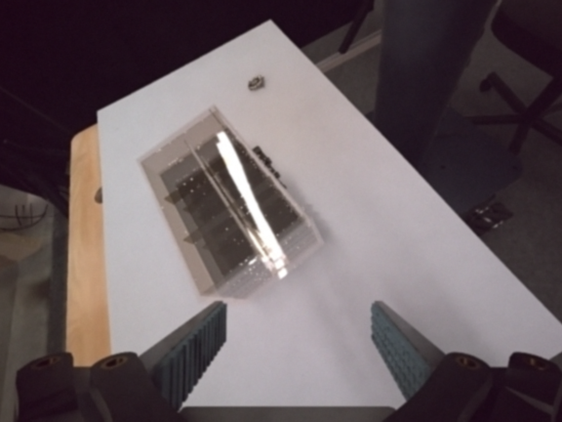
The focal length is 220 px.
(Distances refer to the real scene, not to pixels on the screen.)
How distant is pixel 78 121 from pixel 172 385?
68.15 inches

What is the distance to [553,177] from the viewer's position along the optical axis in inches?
29.04

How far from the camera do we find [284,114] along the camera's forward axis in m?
0.427

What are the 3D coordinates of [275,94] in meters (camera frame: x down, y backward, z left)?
(-0.237, -0.458, 0.001)

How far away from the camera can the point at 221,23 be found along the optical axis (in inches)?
50.31

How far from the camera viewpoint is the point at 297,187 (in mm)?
353

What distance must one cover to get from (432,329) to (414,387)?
0.204 metres

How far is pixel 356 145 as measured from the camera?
35.0 centimetres

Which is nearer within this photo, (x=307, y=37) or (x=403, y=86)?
(x=403, y=86)

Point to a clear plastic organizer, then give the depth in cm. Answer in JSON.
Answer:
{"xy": [220, 226], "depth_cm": 24.3}

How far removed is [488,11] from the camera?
274mm

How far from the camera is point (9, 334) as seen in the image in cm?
125.3

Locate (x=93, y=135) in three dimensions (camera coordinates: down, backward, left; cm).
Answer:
(-18.9, -62.3, 45.4)

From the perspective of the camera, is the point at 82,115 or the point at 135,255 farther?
the point at 82,115

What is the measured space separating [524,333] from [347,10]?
6.213 feet

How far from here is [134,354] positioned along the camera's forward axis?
7.7cm

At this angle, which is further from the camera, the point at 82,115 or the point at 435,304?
the point at 82,115

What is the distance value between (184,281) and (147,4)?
139.3 centimetres
